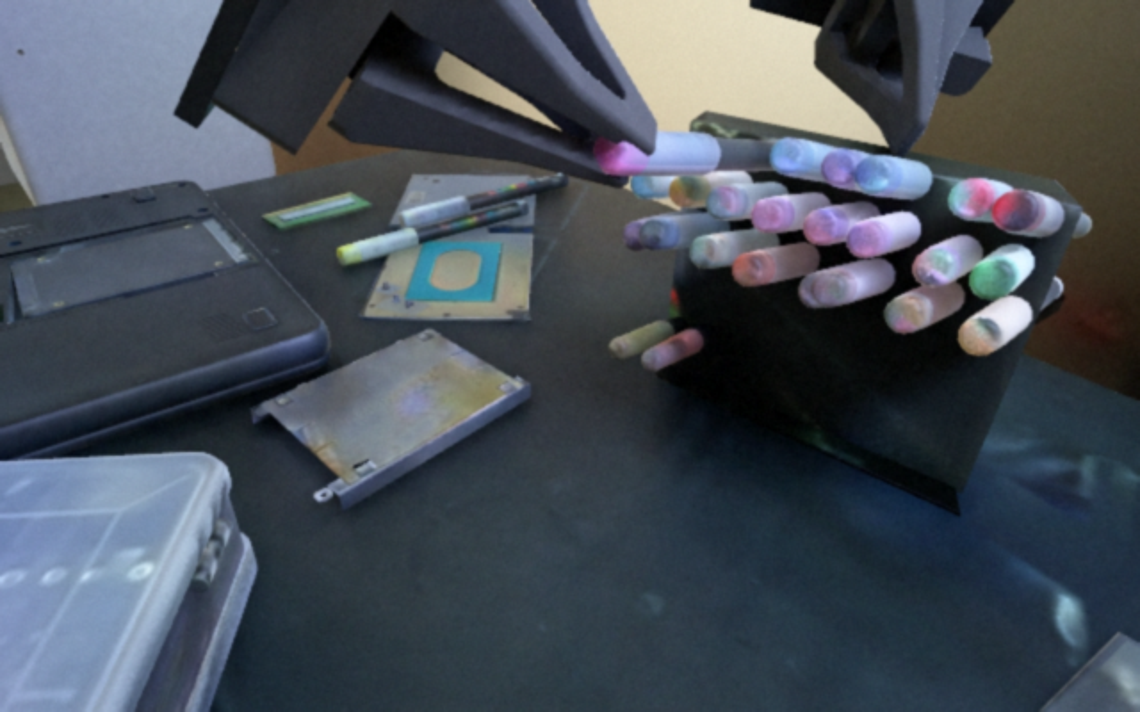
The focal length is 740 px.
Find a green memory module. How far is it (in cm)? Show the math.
Location: (301, 219)
Opposite edges: (269, 224), (362, 199)
Size in the image = sqrt((362 - 269)**2 + (224 - 199)**2) = 96 px
Real size ~ 7.0 cm
Depth = focal length * real size / size in the image = 740 * 7.0 / 96 = 54.0 cm
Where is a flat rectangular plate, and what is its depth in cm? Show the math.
Location: (444, 271)
Opposite edges: (386, 256), (530, 258)
Size in the image = sqrt((530 - 386)**2 + (258 - 256)**2) = 144 px
Real size ~ 9.0 cm
Depth = focal length * real size / size in the image = 740 * 9.0 / 144 = 46.2 cm
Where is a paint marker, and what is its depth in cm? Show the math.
Location: (665, 159)
Opposite edges: (685, 131), (685, 176)
Size in the image = 176 - 131 = 45 px
Real size ~ 1.3 cm
Depth = focal length * real size / size in the image = 740 * 1.3 / 45 = 21.4 cm
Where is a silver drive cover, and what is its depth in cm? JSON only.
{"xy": [396, 415], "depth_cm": 31.9}
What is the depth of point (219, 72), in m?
0.164
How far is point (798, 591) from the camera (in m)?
0.256
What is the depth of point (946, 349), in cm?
27.8
